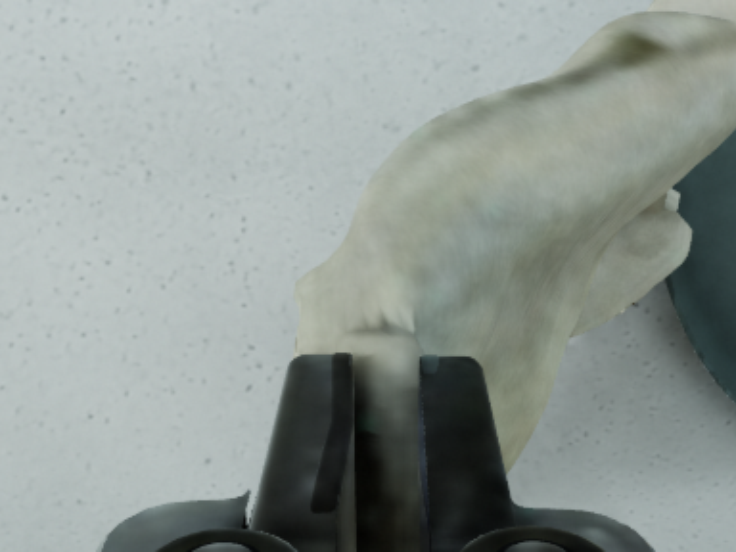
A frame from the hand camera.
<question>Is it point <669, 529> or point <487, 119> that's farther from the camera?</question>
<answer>point <669, 529></answer>
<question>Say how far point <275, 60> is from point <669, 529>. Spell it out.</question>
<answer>two hundred forty-six millimetres</answer>
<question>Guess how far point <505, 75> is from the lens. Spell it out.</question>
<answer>four hundred thirteen millimetres</answer>
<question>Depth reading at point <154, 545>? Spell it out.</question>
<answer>eighty-eight millimetres</answer>
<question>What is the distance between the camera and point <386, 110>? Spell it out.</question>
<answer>four hundred eighteen millimetres</answer>
